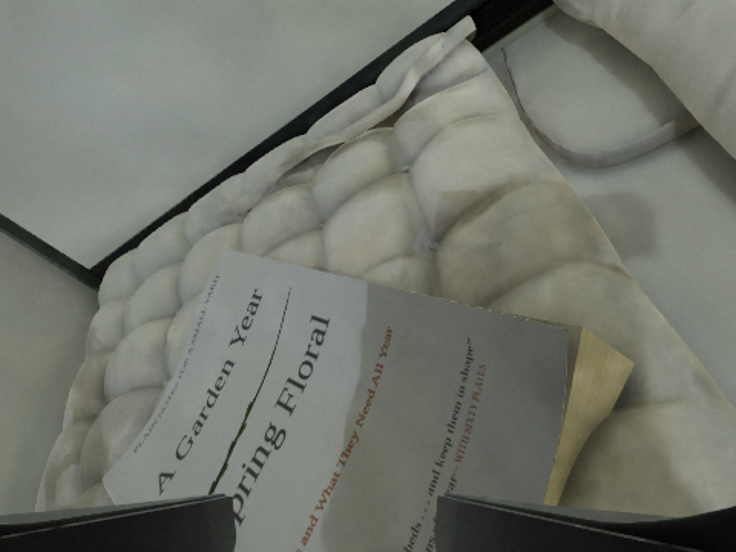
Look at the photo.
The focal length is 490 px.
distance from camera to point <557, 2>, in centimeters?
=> The depth is 34.7 centimeters.
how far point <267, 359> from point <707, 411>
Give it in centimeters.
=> Just about 16.4 centimeters.
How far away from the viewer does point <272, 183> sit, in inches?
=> The depth is 14.8 inches.
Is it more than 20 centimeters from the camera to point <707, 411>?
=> Nope.
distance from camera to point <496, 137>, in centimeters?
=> Depth: 26.1 centimeters.
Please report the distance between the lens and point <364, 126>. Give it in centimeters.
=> Approximately 32.7 centimeters.
